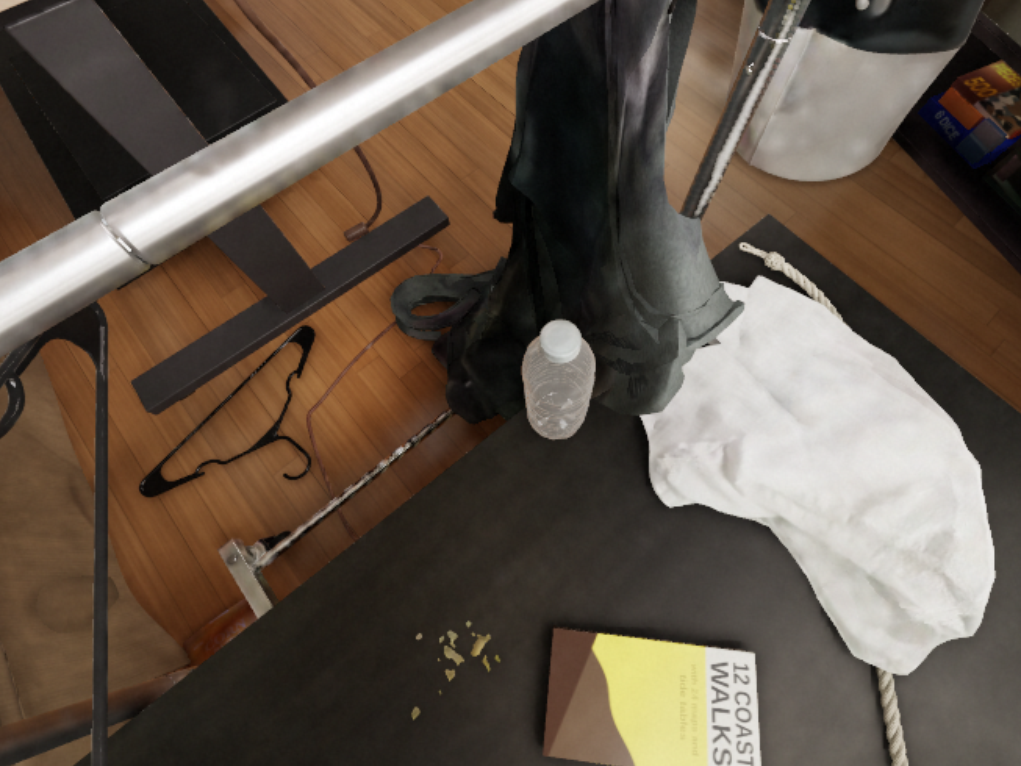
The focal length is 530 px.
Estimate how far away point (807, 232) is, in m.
1.183
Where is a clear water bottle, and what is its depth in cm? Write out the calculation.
Pixel: (569, 394)
Endpoints: (524, 386), (592, 389)
Size in pixels = sqrt((592 - 524)^2 + (389 - 386)^2) = 68 px
Actual size: about 5.5 cm
Distance from the camera = focal length * actual size / size in pixels = 530 * 5.5 / 68 = 42.9 cm
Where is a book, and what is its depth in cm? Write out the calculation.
Pixel: (709, 733)
Endpoints: (549, 692), (758, 718)
Size in pixels = sqrt((758 - 549)^2 + (718 - 692)^2) = 211 px
Actual size: about 17.2 cm
Distance from the camera = focal length * actual size / size in pixels = 530 * 17.2 / 211 = 43.2 cm
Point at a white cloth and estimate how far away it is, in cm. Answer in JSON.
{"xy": [876, 490], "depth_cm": 45.3}
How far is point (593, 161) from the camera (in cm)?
45.3
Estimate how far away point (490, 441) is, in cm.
54.0
